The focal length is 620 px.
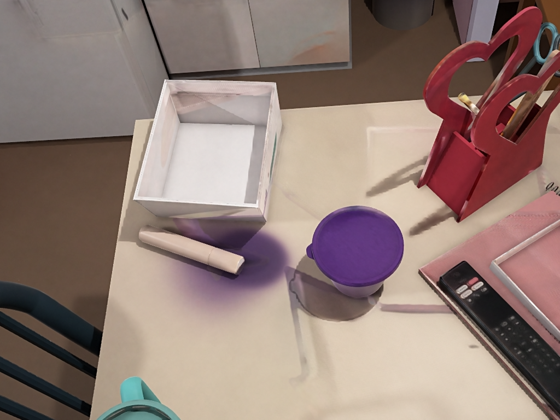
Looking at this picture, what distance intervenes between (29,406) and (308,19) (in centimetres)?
135.9

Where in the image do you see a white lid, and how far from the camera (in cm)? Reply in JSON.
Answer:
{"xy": [526, 242], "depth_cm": 80.2}

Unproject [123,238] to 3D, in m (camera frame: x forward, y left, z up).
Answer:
(0.899, 0.227, -0.041)

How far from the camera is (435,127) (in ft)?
3.119

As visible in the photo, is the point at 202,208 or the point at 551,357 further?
the point at 202,208

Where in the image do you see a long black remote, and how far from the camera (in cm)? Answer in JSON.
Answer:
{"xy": [525, 346], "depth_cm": 72.4}

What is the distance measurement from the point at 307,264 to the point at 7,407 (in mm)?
418

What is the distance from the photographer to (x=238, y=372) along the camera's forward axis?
76.8 centimetres

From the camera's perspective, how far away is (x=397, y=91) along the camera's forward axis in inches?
80.43

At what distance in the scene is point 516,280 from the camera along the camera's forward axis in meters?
0.786

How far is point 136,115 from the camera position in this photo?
1.925 metres

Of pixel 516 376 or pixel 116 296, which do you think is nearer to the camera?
pixel 516 376

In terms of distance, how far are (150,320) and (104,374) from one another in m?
0.089

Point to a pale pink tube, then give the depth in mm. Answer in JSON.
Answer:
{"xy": [192, 251], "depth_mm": 845}

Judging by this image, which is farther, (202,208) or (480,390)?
(202,208)

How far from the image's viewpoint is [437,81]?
720 millimetres

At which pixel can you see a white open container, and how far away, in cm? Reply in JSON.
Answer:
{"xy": [210, 165], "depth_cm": 95.2}

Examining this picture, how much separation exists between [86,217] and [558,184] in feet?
4.649

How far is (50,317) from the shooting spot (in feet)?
2.888

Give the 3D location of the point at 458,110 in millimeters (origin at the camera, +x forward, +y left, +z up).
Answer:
(795, -228, 128)

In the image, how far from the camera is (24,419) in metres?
0.797

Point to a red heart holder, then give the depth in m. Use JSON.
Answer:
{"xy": [467, 176], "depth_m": 0.828}
